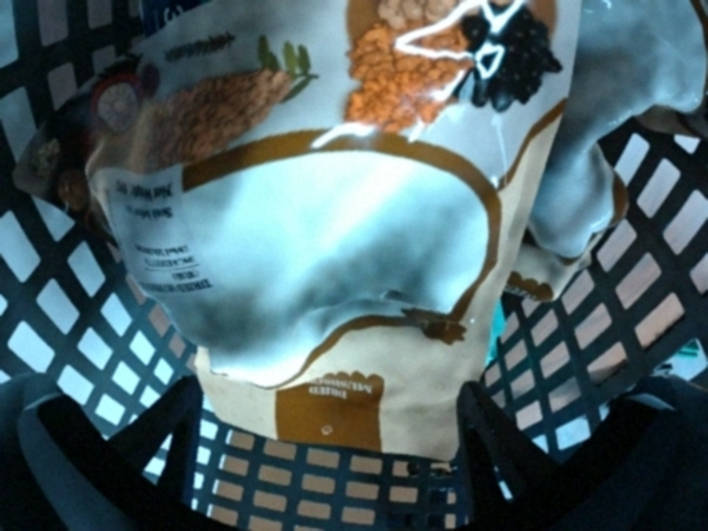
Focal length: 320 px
pixel (69, 58) approach depth from fingertips (mm)	30
L/R of pixel (386, 364) w.r.t. gripper	right
L/R of pixel (69, 58) w.r.t. gripper	left
L/R of pixel (582, 342) w.r.t. gripper	right
lens-to-pixel (386, 364) distance (mm)	139
